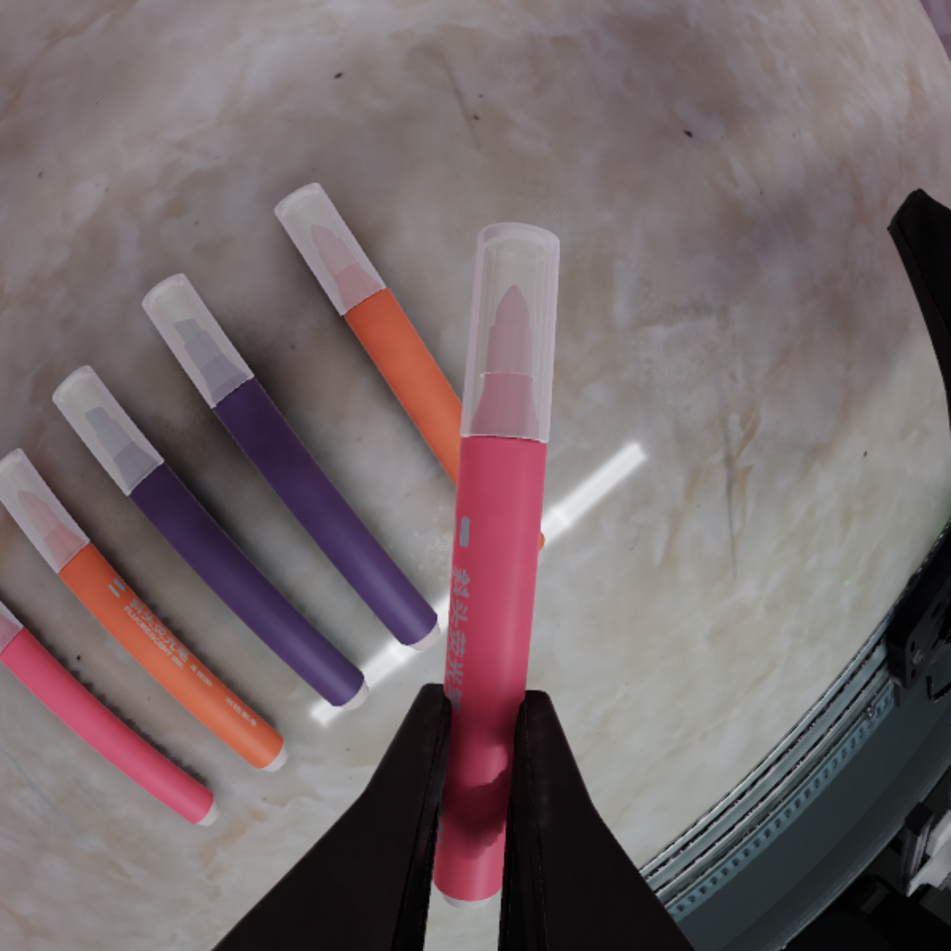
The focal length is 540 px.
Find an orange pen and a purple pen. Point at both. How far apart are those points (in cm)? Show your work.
Orange pen: at (388, 331), depth ≈ 13.8 cm
Purple pen: at (213, 555), depth ≈ 13.8 cm
Offset in the image plane ≈ 7.9 cm
Depth offset = 13.8 − 13.8 = 0.0 cm
Straight-line distance = √(offset in the image plane² + depth offset²) = √(7.9² + 0.0²) = 7.9 cm
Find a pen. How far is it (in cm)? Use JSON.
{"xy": [142, 767], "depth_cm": 14.6}
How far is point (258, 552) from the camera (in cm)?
15.7
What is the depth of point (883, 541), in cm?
26.7
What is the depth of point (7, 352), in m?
0.114
